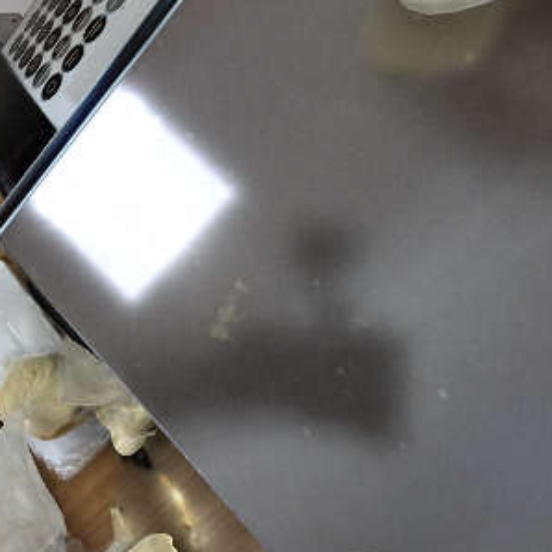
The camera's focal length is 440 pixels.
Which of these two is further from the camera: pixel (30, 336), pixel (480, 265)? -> pixel (30, 336)
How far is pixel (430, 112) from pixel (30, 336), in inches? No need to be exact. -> 13
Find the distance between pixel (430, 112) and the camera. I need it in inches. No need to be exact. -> 6
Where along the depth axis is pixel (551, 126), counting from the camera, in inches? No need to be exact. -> 6
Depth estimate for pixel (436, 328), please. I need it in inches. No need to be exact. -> 6
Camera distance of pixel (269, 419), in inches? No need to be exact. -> 6
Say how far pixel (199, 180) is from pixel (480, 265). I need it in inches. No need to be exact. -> 3
